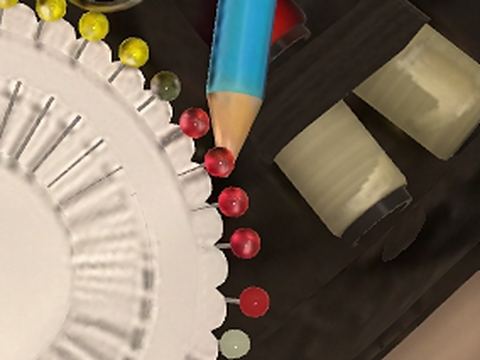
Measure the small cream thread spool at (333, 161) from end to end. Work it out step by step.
Actual span ≈ 1.7 cm
Endpoints: (306, 127), (380, 219)
Span in the image = √((380 - 306)² + (219 - 127)²) = 118 px
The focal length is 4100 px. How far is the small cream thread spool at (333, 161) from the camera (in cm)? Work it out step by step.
Distance = focal length × actual span / span in the image = 4100 × 1.7 / 118 = 59.1 cm
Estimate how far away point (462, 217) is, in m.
0.57
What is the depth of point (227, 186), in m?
0.58
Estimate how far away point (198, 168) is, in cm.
56.1
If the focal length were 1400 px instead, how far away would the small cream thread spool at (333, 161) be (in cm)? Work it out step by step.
Distance = focal length × actual span / span in the image = 1400 × 1.7 / 118 = 20.2 cm
